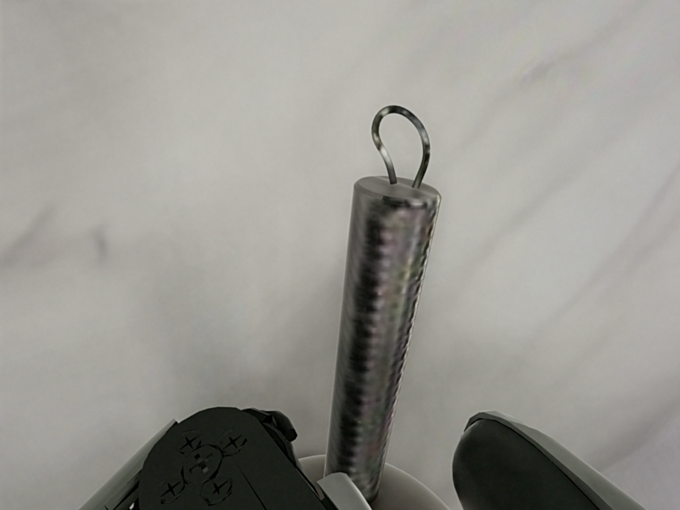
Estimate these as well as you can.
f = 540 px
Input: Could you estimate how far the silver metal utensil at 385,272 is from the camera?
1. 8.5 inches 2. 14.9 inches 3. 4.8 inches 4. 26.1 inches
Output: 3
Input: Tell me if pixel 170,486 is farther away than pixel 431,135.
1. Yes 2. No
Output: 2
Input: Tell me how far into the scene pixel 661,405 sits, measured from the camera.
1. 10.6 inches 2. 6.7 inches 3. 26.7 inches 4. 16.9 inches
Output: 1
